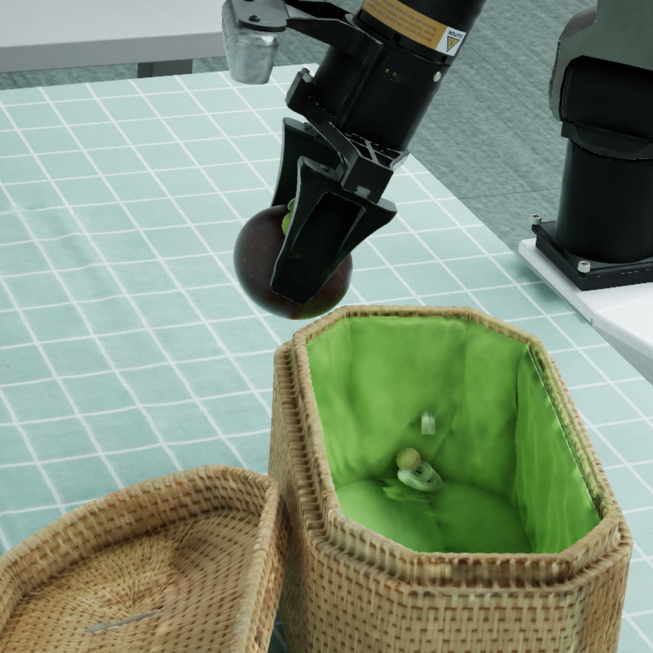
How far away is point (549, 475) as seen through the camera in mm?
1224

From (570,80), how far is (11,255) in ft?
1.327

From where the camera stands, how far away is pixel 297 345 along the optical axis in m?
1.240

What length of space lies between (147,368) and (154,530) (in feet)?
0.824

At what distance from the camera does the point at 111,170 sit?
1.709m

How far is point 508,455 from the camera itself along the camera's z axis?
1.295m

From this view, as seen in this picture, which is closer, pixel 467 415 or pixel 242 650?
pixel 242 650

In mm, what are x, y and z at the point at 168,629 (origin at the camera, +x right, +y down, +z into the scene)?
(-78, 150, 1117)

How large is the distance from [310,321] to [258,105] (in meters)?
0.363

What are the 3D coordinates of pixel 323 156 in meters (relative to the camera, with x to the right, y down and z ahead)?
(-0.002, -0.092, 1.221)

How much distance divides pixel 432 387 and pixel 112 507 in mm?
206

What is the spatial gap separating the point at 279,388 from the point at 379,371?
88 millimetres

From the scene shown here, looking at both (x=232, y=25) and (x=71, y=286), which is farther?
(x=71, y=286)

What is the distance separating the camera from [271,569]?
1.104 meters

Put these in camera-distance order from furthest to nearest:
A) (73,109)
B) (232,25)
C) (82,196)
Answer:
(73,109) > (82,196) > (232,25)

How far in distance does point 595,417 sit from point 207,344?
0.257 m

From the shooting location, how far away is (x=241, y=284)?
119.8 centimetres

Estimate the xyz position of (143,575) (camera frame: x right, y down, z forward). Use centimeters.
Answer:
(-9.5, 12.9, 117.7)

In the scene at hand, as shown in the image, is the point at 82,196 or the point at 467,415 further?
the point at 82,196

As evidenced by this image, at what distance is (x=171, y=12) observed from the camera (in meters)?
2.018

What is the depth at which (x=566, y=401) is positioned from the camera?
1.213 metres

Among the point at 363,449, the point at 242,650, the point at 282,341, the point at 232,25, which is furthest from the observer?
the point at 282,341

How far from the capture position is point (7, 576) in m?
1.195
